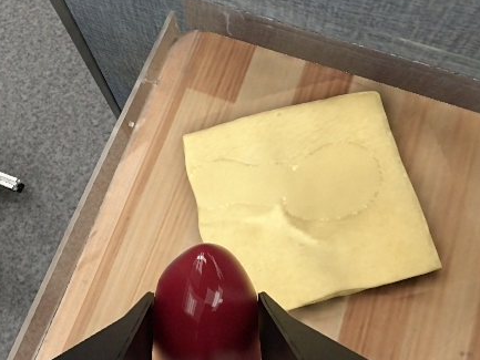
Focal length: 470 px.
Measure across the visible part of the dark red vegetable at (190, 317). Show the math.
True span ≈ 3.7 cm
Opposite edges: (153, 317), (258, 317)
Apparent span = 258 − 153 = 105 px
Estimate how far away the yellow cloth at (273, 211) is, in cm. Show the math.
True span ≈ 11.5 cm
Opposite edges: (199, 232), (407, 175)
Apparent span = √((407 − 199)² + (232 − 175)²) = 216 px
Depth = focal length × true span ÷ apparent span = 470 × 11.5 ÷ 216 = 25.0 cm
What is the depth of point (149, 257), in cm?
25.1
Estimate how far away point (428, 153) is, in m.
0.263
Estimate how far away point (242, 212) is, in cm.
24.6
